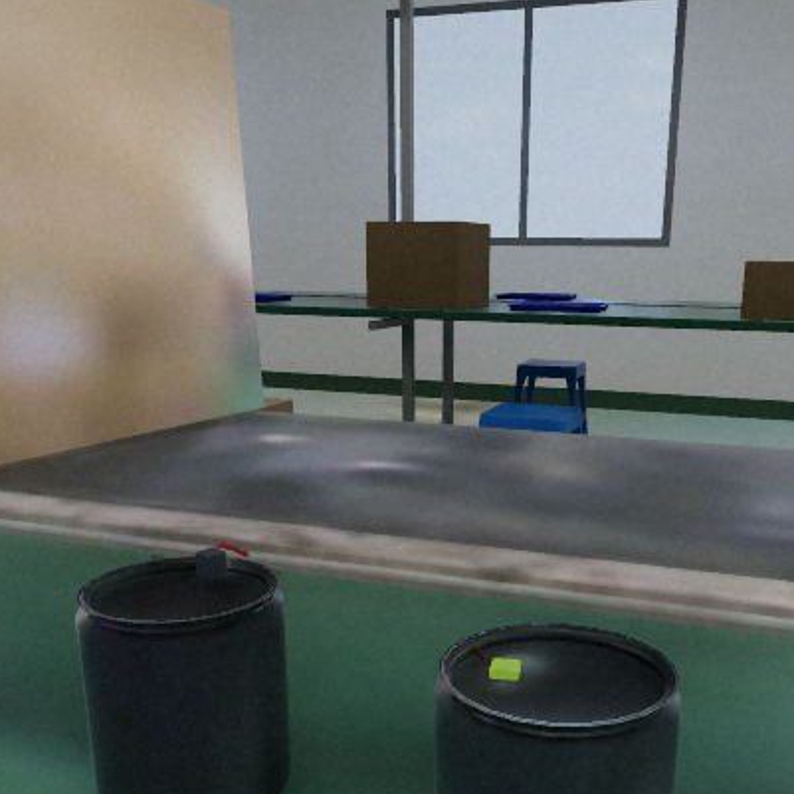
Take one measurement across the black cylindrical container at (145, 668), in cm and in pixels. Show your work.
Actual size ≈ 6.4 cm
Opposite edges: (85, 703), (286, 679)
Size in pixels = √((286 - 85)² + (703 - 679)²) = 202 px
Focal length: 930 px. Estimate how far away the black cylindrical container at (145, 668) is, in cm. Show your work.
Depth = focal length · actual size / size in pixels = 930 · 6.4 / 202 = 29.5 cm
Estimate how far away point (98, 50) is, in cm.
84.5
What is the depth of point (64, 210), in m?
0.832
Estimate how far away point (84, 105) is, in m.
0.838
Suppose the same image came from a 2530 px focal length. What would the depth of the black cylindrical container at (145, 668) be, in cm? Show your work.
Depth = focal length · actual size / size in pixels = 2530 · 6.4 / 202 = 80.2 cm
